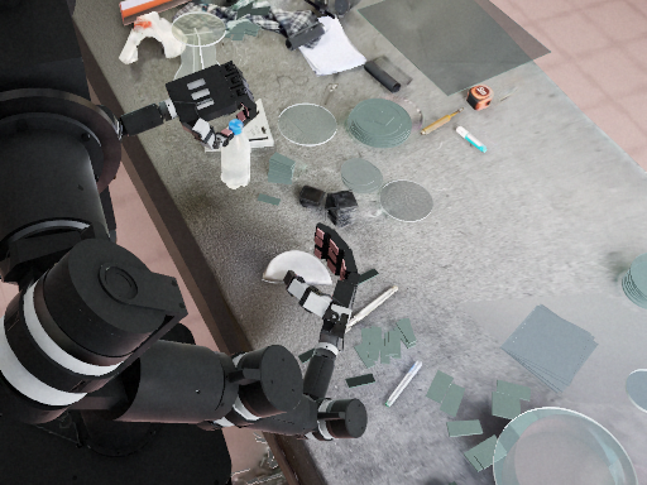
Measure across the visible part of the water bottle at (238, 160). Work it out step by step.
Real span ≈ 7.0 cm
Endpoints: (221, 160), (249, 160)
Span in the image = 249 - 221 = 28 px
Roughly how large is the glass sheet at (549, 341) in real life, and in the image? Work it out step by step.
Real span ≈ 15.1 cm
Endpoints: (522, 327), (581, 358)
Span in the image = √((581 - 522)² + (358 - 327)²) = 67 px
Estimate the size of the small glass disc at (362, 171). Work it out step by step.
Real span ≈ 9.7 cm
Endpoints: (341, 171), (376, 171)
Span in the image = 376 - 341 = 35 px
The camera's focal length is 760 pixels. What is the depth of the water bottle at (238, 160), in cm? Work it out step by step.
Depth = focal length · real span / span in the image = 760 · 7.0 / 28 = 190.0 cm
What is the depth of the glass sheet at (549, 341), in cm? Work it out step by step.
Depth = focal length · real span / span in the image = 760 · 15.1 / 67 = 171.3 cm
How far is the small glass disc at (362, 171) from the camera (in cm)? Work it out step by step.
Depth = focal length · real span / span in the image = 760 · 9.7 / 35 = 210.6 cm
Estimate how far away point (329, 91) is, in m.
2.299
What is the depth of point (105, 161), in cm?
101.5
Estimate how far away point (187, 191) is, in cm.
201.7
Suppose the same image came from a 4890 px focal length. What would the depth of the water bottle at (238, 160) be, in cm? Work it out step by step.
Depth = focal length · real span / span in the image = 4890 · 7.0 / 28 = 1222.5 cm
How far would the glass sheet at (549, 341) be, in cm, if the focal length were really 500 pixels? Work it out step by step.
Depth = focal length · real span / span in the image = 500 · 15.1 / 67 = 112.7 cm
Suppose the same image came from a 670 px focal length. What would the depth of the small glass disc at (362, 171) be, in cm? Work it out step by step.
Depth = focal length · real span / span in the image = 670 · 9.7 / 35 = 185.7 cm
